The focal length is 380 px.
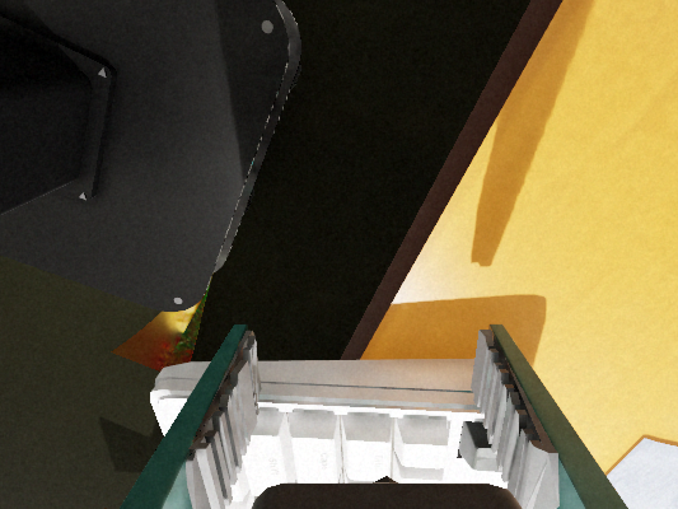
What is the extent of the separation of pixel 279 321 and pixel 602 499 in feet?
3.492

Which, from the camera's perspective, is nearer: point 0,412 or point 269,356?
point 269,356

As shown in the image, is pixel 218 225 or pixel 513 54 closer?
pixel 513 54

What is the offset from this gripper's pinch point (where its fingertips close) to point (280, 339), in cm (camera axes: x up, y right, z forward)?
(-21.3, -17.8, 100.8)

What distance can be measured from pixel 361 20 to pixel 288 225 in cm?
46.9

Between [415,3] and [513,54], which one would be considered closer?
[513,54]

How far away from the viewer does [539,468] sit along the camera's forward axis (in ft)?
0.248

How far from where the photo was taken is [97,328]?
1.138 metres

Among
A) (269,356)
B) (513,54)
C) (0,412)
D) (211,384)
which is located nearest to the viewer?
(211,384)

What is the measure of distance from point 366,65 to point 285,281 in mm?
560

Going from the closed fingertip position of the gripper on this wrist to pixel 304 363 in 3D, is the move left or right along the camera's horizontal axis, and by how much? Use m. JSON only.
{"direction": "left", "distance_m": 0.023}

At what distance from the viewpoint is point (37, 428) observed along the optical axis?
1.356m

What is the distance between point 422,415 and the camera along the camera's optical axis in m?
0.133

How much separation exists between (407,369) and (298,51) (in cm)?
50.0

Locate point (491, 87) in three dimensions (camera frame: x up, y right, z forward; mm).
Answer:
(55, 51, 124)

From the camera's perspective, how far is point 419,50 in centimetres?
75.9

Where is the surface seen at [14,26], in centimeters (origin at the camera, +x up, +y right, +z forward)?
(24.0, -34.0, 42.5)

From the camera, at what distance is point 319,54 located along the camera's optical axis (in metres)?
0.773

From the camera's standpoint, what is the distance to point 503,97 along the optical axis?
11.3 cm

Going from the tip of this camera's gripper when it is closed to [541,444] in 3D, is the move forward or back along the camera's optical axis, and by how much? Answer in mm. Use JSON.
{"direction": "back", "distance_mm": 44}

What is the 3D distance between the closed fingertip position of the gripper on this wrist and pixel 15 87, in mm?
415

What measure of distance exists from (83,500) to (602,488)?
6.670 ft

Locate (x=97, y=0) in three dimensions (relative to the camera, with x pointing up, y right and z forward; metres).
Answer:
(0.267, -0.253, 0.420)

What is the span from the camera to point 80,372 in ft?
4.011

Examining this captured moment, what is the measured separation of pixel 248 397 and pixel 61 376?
1437 mm

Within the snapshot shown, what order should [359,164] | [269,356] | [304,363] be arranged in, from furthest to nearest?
[269,356], [359,164], [304,363]

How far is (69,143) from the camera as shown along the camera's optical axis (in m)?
0.452
